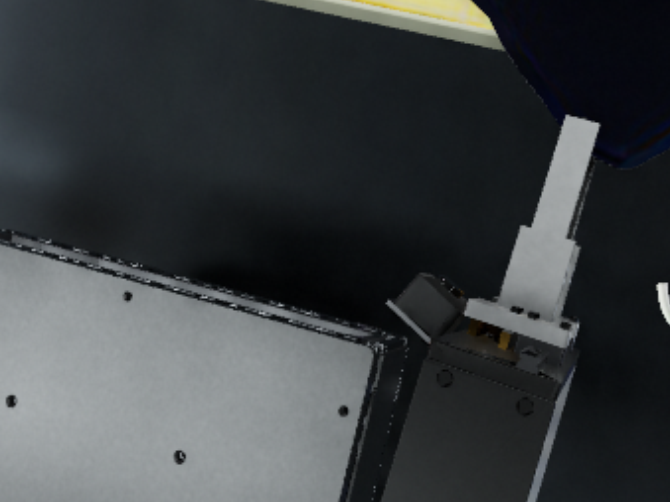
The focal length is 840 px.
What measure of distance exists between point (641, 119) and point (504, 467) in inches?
6.02

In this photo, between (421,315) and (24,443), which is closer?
(421,315)

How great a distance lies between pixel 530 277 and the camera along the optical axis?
0.311 meters

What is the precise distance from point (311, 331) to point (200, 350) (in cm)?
11.0

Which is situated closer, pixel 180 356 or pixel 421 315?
pixel 421 315

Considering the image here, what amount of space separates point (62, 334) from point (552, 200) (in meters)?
0.654

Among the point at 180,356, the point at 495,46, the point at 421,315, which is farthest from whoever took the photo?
the point at 180,356

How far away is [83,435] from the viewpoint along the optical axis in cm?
84.6

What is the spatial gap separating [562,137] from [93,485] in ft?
2.184

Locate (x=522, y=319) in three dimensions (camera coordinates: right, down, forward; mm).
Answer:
(66, 24, 293)

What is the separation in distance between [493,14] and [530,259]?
0.110 metres

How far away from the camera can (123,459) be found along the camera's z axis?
2.728 ft

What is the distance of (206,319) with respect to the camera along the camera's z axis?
2.656 feet

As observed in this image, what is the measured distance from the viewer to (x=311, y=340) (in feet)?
2.544

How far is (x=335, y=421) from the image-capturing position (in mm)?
765

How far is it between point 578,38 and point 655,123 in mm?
48

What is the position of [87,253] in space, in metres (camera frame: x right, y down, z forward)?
(-0.274, 0.001, 0.976)

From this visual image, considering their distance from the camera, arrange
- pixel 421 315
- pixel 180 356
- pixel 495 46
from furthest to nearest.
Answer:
pixel 180 356 > pixel 495 46 > pixel 421 315

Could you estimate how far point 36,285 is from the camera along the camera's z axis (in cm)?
87.0

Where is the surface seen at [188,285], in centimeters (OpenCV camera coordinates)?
(-15.5, 3.5, 92.8)

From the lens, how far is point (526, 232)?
314 mm

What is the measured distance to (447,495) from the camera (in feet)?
0.877
